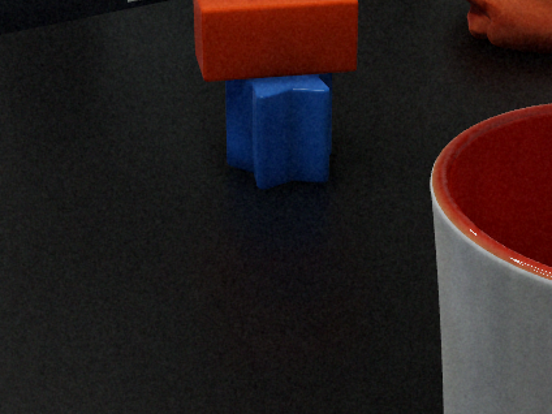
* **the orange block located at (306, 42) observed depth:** 19.3 inches
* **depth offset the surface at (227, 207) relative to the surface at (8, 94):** -3.7 inches
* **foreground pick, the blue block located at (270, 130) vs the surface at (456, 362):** the surface at (456, 362)
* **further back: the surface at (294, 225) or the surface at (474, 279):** the surface at (294, 225)
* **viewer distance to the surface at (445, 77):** 23.5 inches
